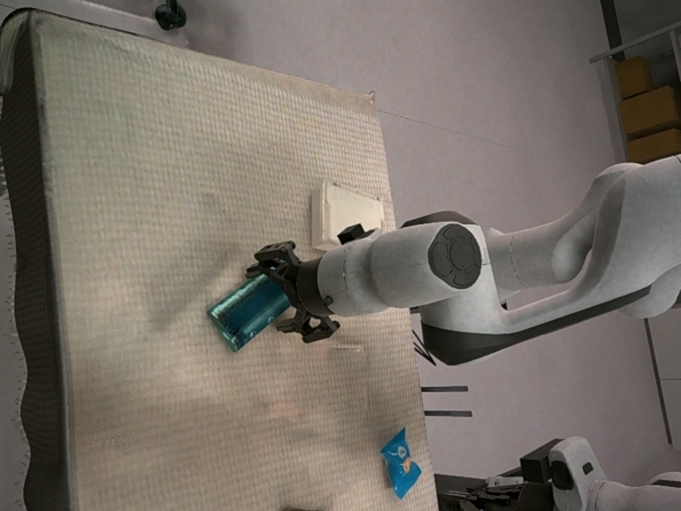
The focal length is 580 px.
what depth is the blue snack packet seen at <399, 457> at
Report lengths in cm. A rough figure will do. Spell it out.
ninety-three centimetres
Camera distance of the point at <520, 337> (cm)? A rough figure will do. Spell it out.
sixty-five centimetres
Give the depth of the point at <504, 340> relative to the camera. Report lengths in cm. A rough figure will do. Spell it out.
sixty-six centimetres
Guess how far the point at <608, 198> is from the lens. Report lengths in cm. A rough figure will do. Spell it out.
sixty-two centimetres
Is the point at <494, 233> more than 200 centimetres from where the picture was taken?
no
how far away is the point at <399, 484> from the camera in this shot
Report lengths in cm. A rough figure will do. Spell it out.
ninety-three centimetres
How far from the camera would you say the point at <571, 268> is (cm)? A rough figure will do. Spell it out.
one hundred one centimetres
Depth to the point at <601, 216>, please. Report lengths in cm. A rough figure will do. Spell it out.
sixty-two centimetres
